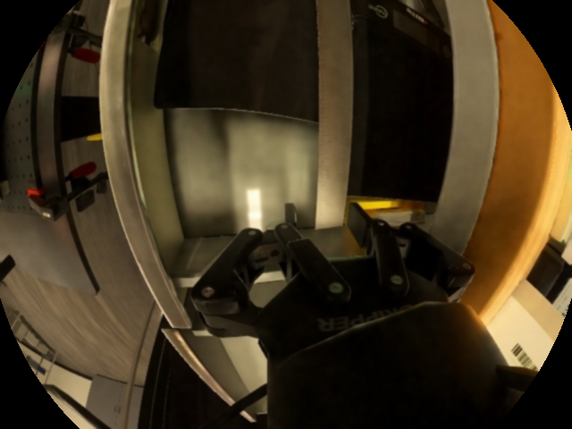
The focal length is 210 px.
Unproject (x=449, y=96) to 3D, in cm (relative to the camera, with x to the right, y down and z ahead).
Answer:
(16.5, -11.9, 13.7)

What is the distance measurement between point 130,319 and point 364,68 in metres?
2.092

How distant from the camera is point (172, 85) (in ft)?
0.311

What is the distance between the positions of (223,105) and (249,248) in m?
0.088

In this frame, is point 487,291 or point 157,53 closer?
point 487,291

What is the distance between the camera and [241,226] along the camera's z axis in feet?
0.608

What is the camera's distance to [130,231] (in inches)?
3.54

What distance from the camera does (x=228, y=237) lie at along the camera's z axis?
0.605 ft

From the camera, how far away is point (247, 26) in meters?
0.088

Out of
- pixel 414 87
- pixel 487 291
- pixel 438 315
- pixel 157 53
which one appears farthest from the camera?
pixel 414 87

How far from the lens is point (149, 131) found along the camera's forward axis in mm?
110

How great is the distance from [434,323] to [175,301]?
0.140 metres

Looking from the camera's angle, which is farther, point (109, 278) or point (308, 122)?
point (109, 278)

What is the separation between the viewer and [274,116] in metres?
0.149

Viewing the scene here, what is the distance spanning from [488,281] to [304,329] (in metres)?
0.113

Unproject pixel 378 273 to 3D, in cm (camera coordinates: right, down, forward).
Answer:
(4.0, 2.6, 8.1)

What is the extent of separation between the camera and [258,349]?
295mm
